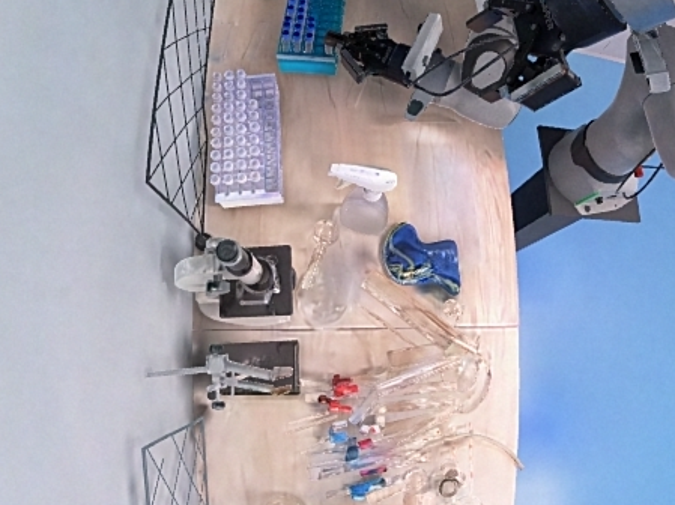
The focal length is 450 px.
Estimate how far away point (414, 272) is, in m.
0.762
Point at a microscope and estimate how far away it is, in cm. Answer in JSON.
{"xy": [253, 275], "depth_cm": 58.4}
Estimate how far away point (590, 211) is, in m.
0.780
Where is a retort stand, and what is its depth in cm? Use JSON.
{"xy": [227, 374], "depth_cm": 78.0}
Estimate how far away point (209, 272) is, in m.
0.553
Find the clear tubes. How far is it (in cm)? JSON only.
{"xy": [450, 393], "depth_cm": 77.4}
